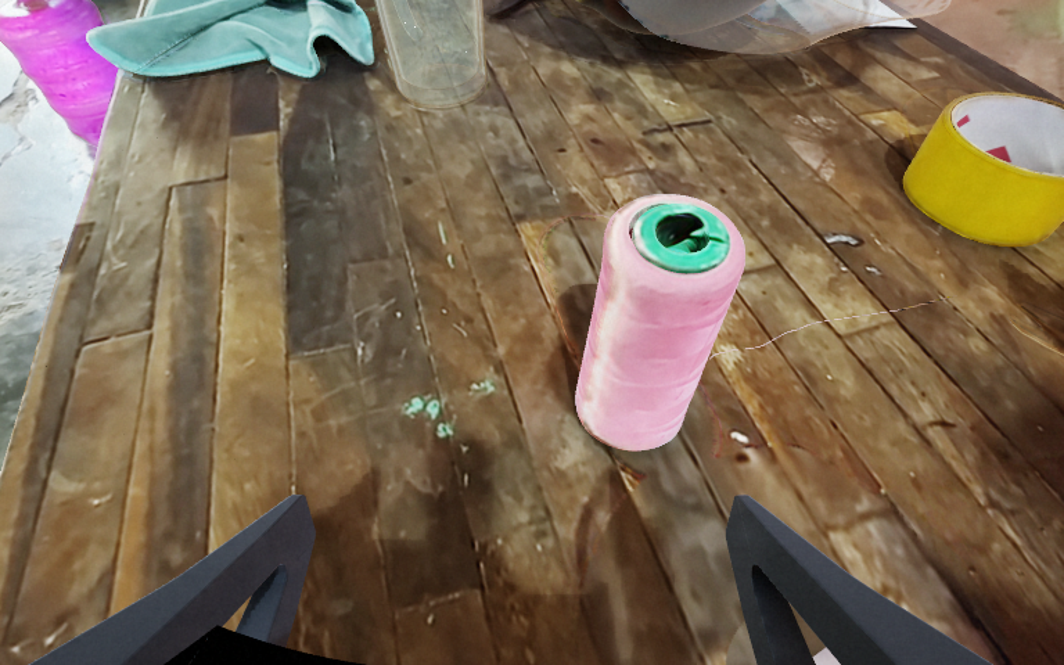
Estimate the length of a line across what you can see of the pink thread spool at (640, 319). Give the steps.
Real size ~ 4.4 cm
Endpoints: (593, 311), (717, 334)
Apparent size = sqrt((717 - 593)**2 + (334 - 311)**2) = 126 px
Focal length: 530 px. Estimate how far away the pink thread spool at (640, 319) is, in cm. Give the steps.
Distance from the camera = focal length * real size / apparent size = 530 * 4.4 / 126 = 18.5 cm
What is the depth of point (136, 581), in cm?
21.6
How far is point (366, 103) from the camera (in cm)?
43.0
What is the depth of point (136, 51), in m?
0.44
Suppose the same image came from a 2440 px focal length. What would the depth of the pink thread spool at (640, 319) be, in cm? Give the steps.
Distance from the camera = focal length * real size / apparent size = 2440 * 4.4 / 126 = 85.2 cm
